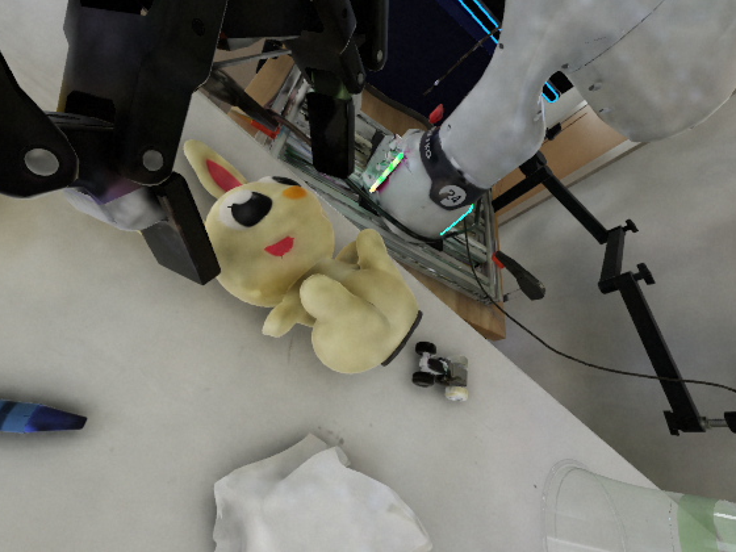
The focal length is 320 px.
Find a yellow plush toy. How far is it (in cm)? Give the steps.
Position in the image: (287, 220)
Opposite edges: (209, 214), (409, 337)
Size in pixels = √((409 - 209)² + (337 - 214)²) = 235 px
True size ≈ 9.2 cm
Depth = focal length · true size / size in pixels = 320 · 9.2 / 235 = 12.5 cm
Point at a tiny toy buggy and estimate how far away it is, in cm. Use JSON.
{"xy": [442, 371], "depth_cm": 18.4}
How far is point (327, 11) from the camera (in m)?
0.101
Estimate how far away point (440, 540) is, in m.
0.154
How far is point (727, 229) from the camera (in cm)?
93.1
